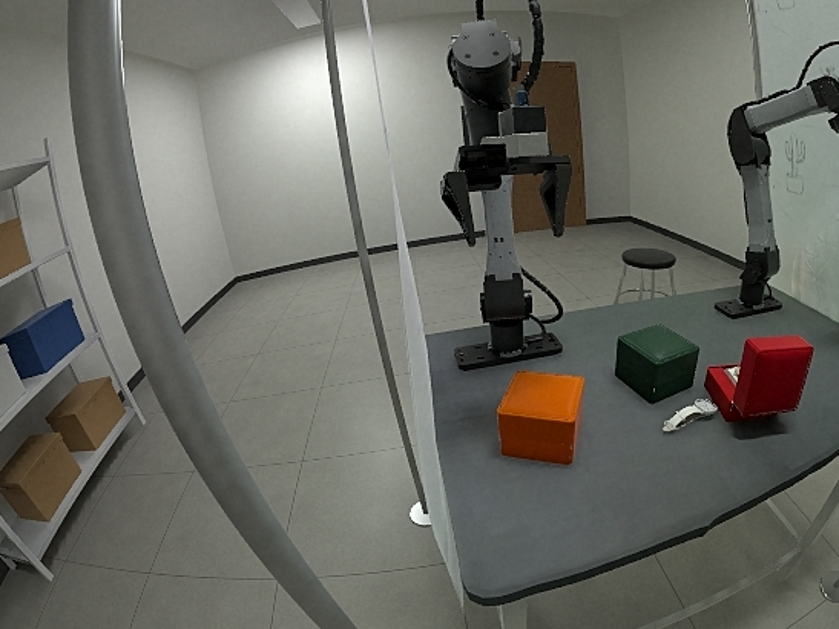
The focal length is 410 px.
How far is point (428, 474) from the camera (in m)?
0.357
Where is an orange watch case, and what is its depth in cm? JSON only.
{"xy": [552, 437], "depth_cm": 48.5}
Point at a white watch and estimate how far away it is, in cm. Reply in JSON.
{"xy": [681, 418], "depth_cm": 51.7}
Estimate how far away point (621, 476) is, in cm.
46.8
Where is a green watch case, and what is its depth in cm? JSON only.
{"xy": [651, 361], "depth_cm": 55.8}
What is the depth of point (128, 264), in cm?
10.3
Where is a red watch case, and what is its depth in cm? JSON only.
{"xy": [758, 379], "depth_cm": 43.3}
